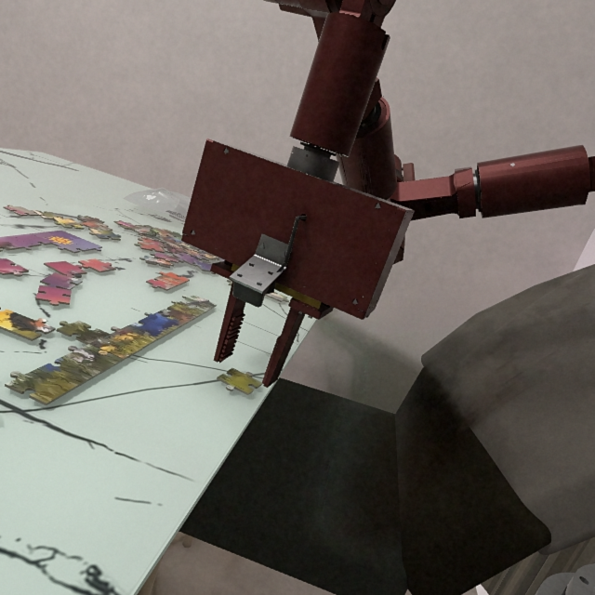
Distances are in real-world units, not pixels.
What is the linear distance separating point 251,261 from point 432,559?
0.496 meters

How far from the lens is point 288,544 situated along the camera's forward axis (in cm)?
65.2

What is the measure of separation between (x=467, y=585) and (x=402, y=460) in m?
0.283

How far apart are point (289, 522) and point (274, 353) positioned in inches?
15.27

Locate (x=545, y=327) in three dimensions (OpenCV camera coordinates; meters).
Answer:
(0.416, 0.051, 0.800)

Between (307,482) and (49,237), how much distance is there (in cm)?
51.7

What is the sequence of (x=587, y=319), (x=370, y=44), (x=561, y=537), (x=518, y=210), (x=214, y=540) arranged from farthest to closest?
1. (x=587, y=319)
2. (x=214, y=540)
3. (x=518, y=210)
4. (x=561, y=537)
5. (x=370, y=44)

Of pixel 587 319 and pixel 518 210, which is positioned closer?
pixel 518 210

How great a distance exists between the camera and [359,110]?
1.092 feet

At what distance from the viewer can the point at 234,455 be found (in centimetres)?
76.2

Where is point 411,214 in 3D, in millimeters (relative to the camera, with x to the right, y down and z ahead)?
(83, -61, 349)

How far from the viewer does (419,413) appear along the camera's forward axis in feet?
2.860

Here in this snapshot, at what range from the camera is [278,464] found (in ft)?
2.544

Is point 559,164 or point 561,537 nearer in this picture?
point 561,537

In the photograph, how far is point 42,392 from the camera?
307 millimetres

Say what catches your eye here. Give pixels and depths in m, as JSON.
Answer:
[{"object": "clear plastic bag", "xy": [160, 203], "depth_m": 0.899}, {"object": "olive puzzle strip", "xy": [47, 379], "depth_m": 0.322}]

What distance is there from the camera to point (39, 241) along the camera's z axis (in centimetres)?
56.5

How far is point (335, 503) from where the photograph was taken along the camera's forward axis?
731mm
